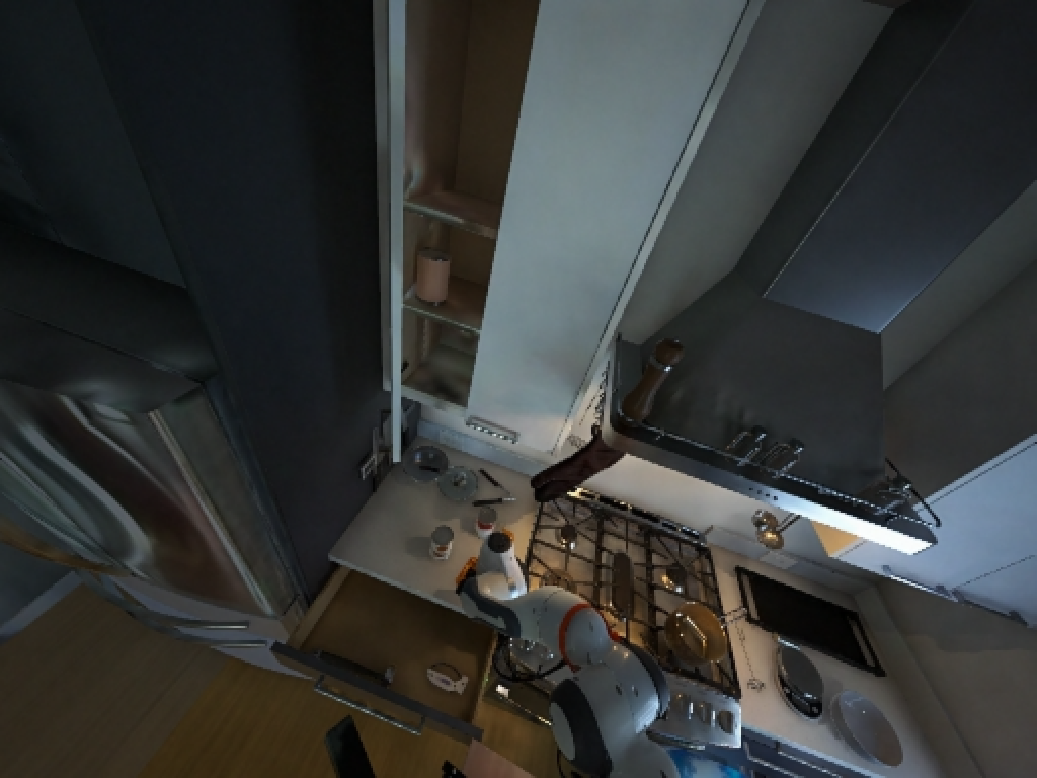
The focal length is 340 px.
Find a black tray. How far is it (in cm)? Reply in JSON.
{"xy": [774, 606], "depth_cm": 138.2}
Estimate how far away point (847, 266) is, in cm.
69.7
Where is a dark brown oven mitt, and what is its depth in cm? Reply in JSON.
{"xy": [590, 458], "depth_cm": 104.0}
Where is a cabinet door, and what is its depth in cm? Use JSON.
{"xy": [639, 55], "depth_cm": 53.9}
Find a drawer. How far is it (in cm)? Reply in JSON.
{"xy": [363, 602], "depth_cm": 124.7}
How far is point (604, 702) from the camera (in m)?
0.528
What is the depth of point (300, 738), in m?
1.428
